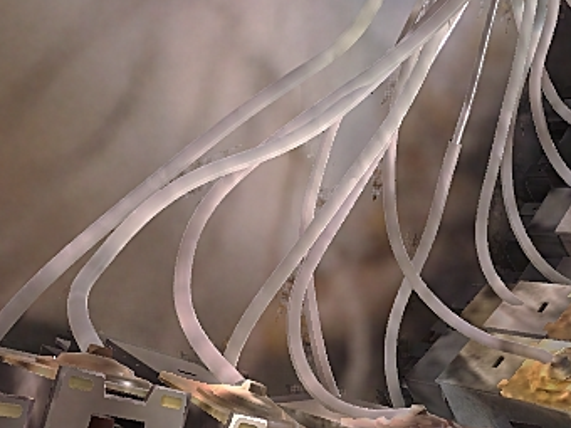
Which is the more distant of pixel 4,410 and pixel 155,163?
pixel 155,163
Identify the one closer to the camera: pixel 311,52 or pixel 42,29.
pixel 42,29
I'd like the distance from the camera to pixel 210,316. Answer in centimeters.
20.9
